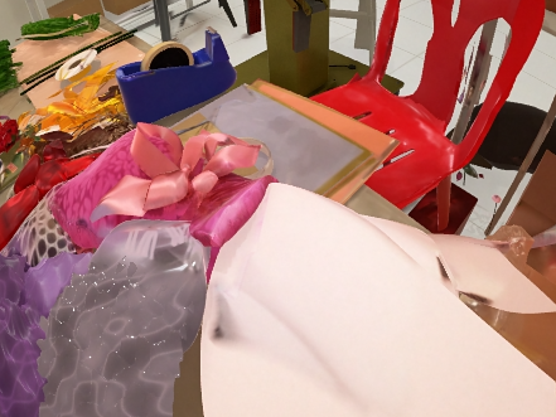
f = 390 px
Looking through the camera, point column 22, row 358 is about 30.4 cm away.
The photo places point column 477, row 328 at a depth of 30.0 cm.
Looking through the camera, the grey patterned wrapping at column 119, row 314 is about 32.6 cm away.
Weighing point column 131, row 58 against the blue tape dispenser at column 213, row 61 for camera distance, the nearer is the blue tape dispenser at column 213, row 61.
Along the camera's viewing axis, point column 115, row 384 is 28.6 cm out.
